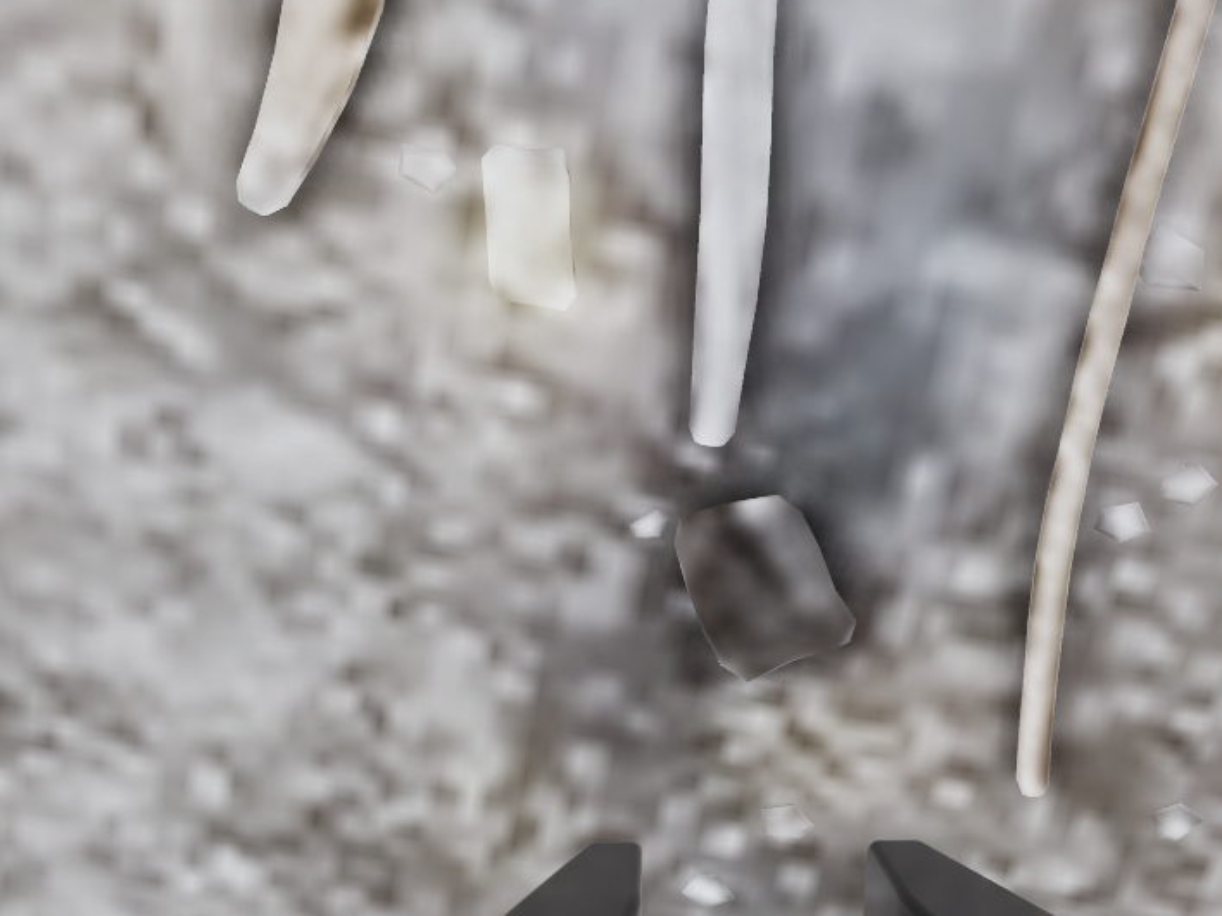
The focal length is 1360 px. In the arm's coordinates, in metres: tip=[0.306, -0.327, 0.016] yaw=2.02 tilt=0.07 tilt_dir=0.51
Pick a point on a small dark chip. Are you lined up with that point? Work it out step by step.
Small dark chip: at (756, 599)
Going straight down, the gripper lands at: (723, 704)
Error right in the picture ~ 0.003 m
Error up in the picture ~ 0.015 m
Picture right, in the arm's axes = (cos(yaw), sin(yaw)) = (cos(2.02), sin(2.02)) = (-0.434, 0.901)
Picture up, in the arm's axes = (-sin(yaw), cos(yaw)) = (-0.901, -0.434)
Move = error right * picture right + error up * picture up = 0.003 * (-0.434, 0.901) + 0.015 * (-0.901, -0.434) = (-0.015, -0.004) m
Target = tip + move = (0.306, -0.327) + (-0.015, -0.004) = (0.291, -0.331) m
Length of the move = sqrt((-0.015)**2 + (-0.004)**2) = 0.016 m
Lined up (within 0.02 m)? 0.016 < 0.02, so yes
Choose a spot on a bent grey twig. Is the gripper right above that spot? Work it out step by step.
Bent grey twig: at (730, 275)
Going straight down, the gripper lands at: (723, 704)
Error right in the picture ~ 0.000 m
Error up in the picture ~ 0.047 m
Picture right, in the arm's axes = (cos(yaw), sin(yaw)) = (cos(2.02), sin(2.02)) = (-0.434, 0.901)
Picture up, in the arm's axes = (-sin(yaw), cos(yaw)) = (-0.901, -0.434)
Move = error right * picture right + error up * picture up = 0.000 * (-0.434, 0.901) + 0.047 * (-0.901, -0.434) = (-0.042, -0.020) m
Target = tip + move = (0.306, -0.327) + (-0.042, -0.020) = (0.264, -0.347) m
Length of the move = sqrt((-0.042)**2 + (-0.020)**2) = 0.047 m
Lined up (within 0.02 m)? 0.047 >= 0.02, so no
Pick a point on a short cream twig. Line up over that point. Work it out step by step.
Short cream twig: at (302, 73)
Going straight down, the gripper lands at: (723, 704)
Error right in the picture ~ -0.038 m
Error up in the picture ~ 0.064 m
Picture right, in the arm's axes = (cos(yaw), sin(yaw)) = (cos(2.02), sin(2.02)) = (-0.434, 0.901)
Picture up, in the arm's axes = (-sin(yaw), cos(yaw)) = (-0.901, -0.434)
Move = error right * picture right + error up * picture up = -0.038 * (-0.434, 0.901) + 0.064 * (-0.901, -0.434) = (-0.041, -0.062) m
Target = tip + move = (0.306, -0.327) + (-0.041, -0.062) = (0.265, -0.389) m
Length of the move = sqrt((-0.041)**2 + (-0.062)**2) = 0.074 m
Lined up to begin with (within 0.02 m)? 0.074 >= 0.02, so no
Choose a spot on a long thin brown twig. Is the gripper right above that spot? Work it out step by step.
Long thin brown twig: at (1181, 37)
Going straight down, the gripper lands at: (723, 704)
Error right in the picture ~ 0.040 m
Error up in the picture ~ 0.067 m
Picture right, in the arm's axes = (cos(yaw), sin(yaw)) = (cos(2.02), sin(2.02)) = (-0.434, 0.901)
Picture up, in the arm's axes = (-sin(yaw), cos(yaw)) = (-0.901, -0.434)
Move = error right * picture right + error up * picture up = 0.040 * (-0.434, 0.901) + 0.067 * (-0.901, -0.434) = (-0.078, 0.007) m
Target = tip + move = (0.306, -0.327) + (-0.078, 0.007) = (0.228, -0.320) m
Length of the move = sqrt((-0.078)**2 + 0.007**2) = 0.078 m
Lined up (within 0.02 m)? 0.078 >= 0.02, so no
